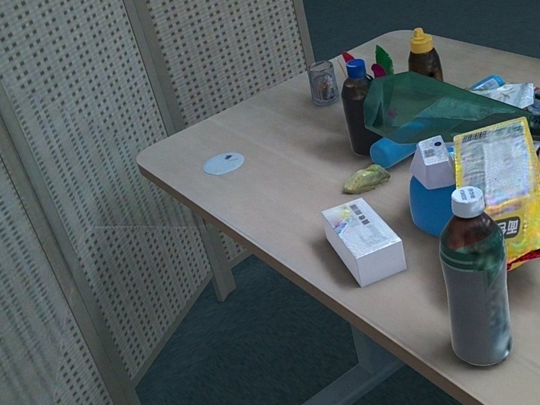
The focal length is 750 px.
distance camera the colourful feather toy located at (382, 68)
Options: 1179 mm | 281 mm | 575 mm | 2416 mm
1179 mm
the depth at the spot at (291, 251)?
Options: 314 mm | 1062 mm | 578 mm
1062 mm
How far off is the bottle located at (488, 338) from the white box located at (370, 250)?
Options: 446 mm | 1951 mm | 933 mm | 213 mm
213 mm
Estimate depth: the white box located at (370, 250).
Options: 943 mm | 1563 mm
943 mm
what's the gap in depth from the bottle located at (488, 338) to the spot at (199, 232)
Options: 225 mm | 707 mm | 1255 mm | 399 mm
1255 mm
